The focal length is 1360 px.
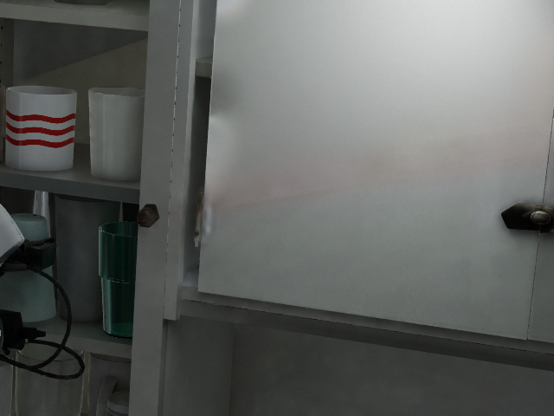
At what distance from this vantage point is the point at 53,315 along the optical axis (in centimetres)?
179.1

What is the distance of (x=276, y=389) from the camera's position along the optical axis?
6.585ft

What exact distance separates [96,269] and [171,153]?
246 millimetres

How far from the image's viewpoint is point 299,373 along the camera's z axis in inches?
78.44

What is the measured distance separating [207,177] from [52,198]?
339 mm

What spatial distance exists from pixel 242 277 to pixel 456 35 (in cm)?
38.6

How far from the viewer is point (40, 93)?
182.5cm

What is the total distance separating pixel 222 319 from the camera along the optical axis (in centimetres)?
167.4

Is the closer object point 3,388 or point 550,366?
point 550,366

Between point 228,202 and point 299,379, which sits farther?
point 299,379

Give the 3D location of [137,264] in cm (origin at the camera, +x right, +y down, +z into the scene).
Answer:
(-17.2, 7.0, 167.2)

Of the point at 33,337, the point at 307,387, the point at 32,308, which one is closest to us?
the point at 33,337

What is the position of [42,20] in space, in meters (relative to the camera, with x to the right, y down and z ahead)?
(-0.290, -0.232, 1.689)

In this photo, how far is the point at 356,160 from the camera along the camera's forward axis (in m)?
1.577

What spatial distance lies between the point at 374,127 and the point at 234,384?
605 millimetres

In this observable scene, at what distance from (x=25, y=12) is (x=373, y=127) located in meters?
0.468

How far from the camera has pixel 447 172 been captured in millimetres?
1552

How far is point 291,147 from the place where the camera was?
5.231 ft

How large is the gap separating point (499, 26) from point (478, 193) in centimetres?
19.0

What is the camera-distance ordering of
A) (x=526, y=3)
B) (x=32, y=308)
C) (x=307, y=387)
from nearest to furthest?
(x=526, y=3) → (x=32, y=308) → (x=307, y=387)

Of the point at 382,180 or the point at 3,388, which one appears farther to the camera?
the point at 3,388

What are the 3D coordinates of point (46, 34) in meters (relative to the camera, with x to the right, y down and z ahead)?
(-0.337, -0.253, 1.987)

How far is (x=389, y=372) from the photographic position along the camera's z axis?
77.02 inches
